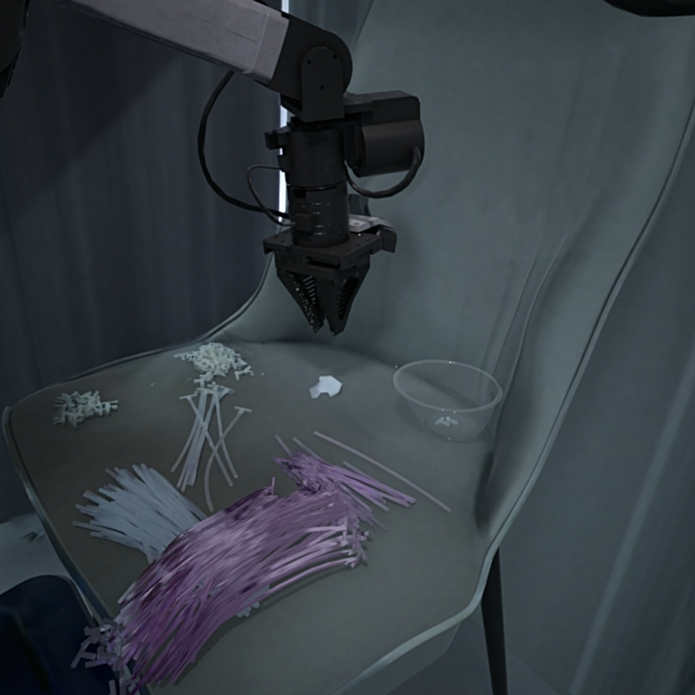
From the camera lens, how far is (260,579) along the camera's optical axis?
448mm

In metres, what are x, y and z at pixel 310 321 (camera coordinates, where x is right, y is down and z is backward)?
(-0.038, -0.027, -0.676)

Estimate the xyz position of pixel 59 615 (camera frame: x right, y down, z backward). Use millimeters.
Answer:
(-250, 233, -570)

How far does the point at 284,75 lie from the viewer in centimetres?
52.8

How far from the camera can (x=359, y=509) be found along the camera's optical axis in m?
0.55

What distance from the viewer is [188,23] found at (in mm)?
494

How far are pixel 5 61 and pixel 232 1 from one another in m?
0.17

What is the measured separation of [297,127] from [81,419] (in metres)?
0.34

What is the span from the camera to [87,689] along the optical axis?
0.51 m

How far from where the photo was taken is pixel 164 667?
1.353ft

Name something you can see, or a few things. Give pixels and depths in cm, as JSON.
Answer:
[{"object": "clear bowl", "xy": [439, 385], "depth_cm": 70.9}]

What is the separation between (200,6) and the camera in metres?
0.49

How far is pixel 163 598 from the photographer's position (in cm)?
44.4

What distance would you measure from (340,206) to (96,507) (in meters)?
0.33

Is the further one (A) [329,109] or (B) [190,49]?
(A) [329,109]

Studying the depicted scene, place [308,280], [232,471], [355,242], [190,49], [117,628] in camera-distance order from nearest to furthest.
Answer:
[117,628], [190,49], [232,471], [355,242], [308,280]

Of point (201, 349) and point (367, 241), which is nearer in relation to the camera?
point (367, 241)

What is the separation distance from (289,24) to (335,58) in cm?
4.4
